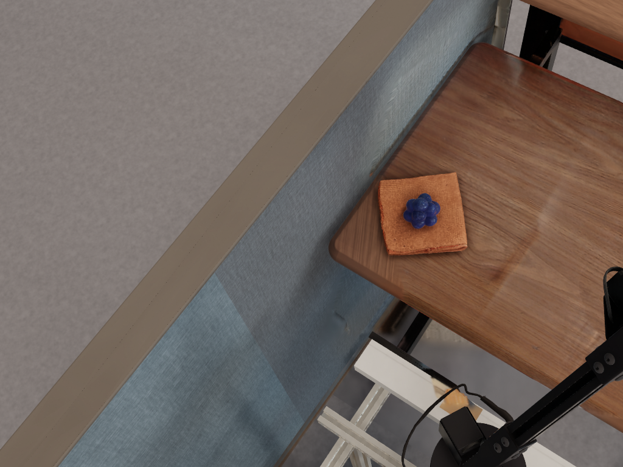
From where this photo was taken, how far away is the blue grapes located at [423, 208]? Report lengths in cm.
99.7 cm

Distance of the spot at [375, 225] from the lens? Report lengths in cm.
103.8 cm

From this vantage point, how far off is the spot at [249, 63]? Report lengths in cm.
195.4 cm

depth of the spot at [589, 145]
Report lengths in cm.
105.3 cm

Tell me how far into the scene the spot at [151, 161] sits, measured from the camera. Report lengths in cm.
186.6 cm

